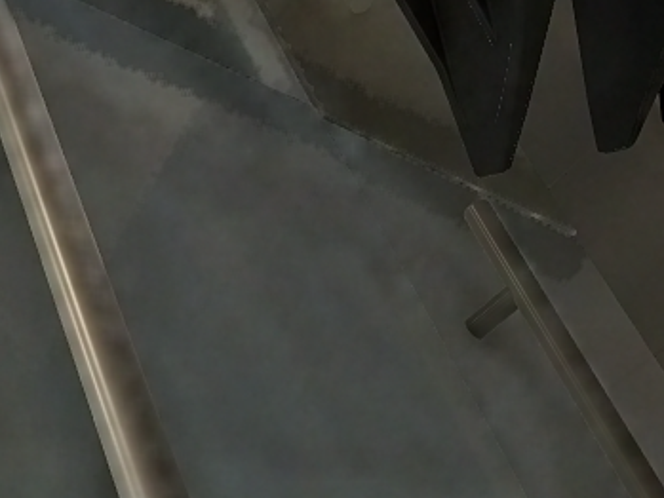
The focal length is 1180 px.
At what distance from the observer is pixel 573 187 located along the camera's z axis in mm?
1079

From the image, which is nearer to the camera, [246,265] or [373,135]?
[246,265]

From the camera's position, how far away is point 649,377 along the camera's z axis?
0.605 m

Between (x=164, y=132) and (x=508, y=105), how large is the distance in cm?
15.9

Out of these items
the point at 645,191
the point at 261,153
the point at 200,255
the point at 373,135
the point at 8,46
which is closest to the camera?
the point at 8,46

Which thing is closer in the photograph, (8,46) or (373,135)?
(8,46)

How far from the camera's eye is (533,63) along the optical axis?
0.264 m

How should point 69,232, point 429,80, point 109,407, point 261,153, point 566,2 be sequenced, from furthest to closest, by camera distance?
point 566,2, point 429,80, point 261,153, point 69,232, point 109,407

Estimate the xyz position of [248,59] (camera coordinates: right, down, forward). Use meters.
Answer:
(-0.035, -0.080, 0.502)

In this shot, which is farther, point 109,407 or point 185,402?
point 185,402

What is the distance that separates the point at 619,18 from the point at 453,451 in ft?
0.521

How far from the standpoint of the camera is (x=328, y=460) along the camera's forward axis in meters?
0.331

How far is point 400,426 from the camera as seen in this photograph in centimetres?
37.3

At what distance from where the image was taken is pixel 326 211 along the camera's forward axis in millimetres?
444

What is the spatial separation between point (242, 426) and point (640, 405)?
30.5 centimetres

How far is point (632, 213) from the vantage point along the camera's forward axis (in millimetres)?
1033

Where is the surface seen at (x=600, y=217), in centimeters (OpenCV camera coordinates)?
(24.2, -2.8, 105.3)

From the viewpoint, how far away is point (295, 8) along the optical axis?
0.590 meters

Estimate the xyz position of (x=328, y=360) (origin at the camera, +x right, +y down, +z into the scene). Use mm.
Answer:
(-1, 35, 370)

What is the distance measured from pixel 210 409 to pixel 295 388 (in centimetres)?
4.2

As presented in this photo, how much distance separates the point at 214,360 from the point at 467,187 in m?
0.297

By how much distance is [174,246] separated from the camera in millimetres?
351
